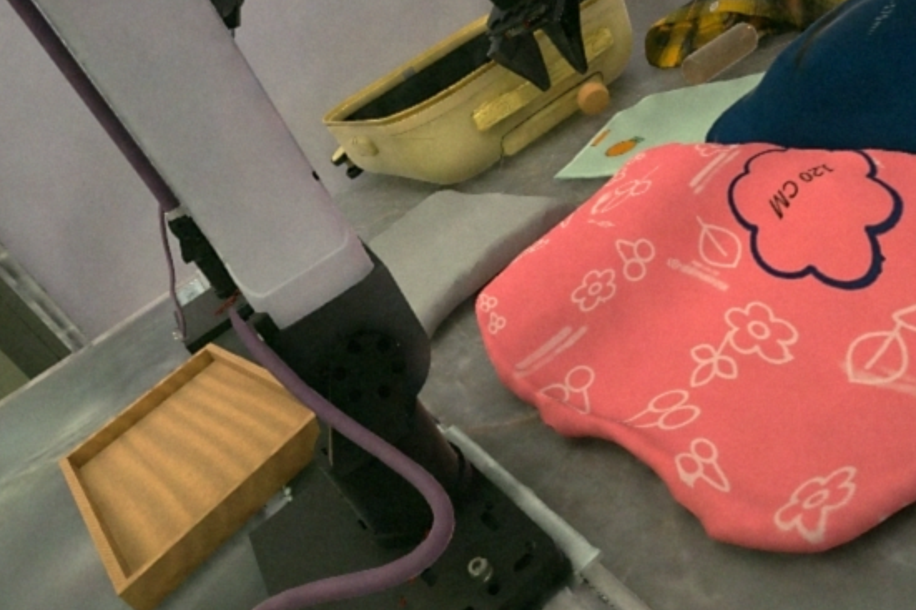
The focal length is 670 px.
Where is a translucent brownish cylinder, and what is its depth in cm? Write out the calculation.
Location: (728, 54)
Edge pixels: (685, 77), (766, 23)
Apparent size = √((766 − 685)² + (77 − 23)²) = 97 px
Physical size ≈ 11.3 cm
Depth = focal length × physical size / apparent size = 670 × 11.3 / 97 = 78.1 cm
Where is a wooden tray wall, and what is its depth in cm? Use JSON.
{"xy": [78, 452], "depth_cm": 65.9}
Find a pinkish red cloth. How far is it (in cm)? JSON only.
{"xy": [798, 364], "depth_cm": 34.3}
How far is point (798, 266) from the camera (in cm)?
39.3
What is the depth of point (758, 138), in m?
0.512
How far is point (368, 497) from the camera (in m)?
0.340
